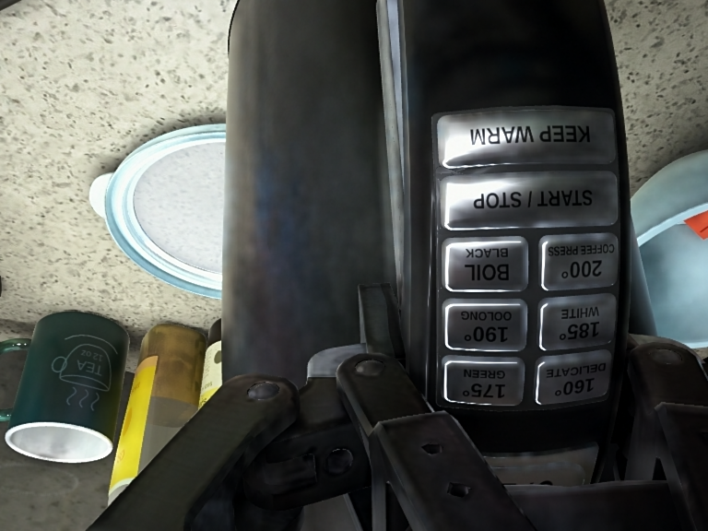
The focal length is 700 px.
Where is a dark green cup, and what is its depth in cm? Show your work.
Position in the image: (81, 388)
Endpoints: (64, 311), (64, 461)
Size in the image = 461 - 311 = 150 px
True size ~ 13.5 cm
Depth = focal length * true size / size in the image = 700 * 13.5 / 150 = 63.0 cm
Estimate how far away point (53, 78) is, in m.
0.418
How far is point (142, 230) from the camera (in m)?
0.528
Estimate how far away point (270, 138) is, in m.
0.223
